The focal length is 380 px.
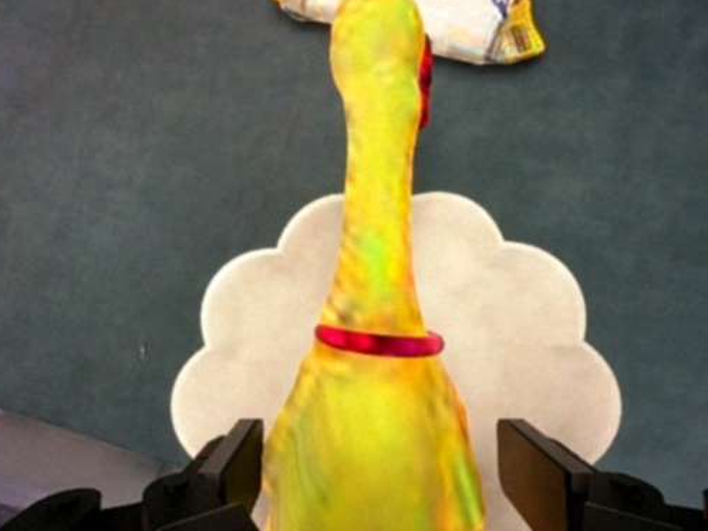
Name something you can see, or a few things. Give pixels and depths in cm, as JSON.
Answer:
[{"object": "yellow rubber chicken", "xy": [403, 470], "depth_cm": 9.4}]

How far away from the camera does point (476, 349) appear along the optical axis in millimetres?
171

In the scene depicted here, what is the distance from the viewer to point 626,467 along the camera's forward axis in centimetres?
33.5

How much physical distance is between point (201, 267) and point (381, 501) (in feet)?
0.932

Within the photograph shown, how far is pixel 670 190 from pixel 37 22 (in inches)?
23.48

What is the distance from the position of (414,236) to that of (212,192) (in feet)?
0.772

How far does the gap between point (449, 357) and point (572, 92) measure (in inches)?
11.98

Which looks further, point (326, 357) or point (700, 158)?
point (700, 158)

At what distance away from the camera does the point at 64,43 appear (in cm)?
33.4

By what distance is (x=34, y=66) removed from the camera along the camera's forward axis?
13.10 inches

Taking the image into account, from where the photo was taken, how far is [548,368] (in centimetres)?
16.3

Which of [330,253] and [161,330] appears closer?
[330,253]

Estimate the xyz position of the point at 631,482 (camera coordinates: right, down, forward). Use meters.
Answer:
(0.055, 0.042, 0.078)

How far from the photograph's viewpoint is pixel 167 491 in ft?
0.246

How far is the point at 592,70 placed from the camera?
13.47 inches

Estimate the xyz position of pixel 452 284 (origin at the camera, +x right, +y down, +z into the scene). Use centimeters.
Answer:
(4.3, 0.8, 16.9)

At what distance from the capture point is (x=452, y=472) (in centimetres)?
10.3
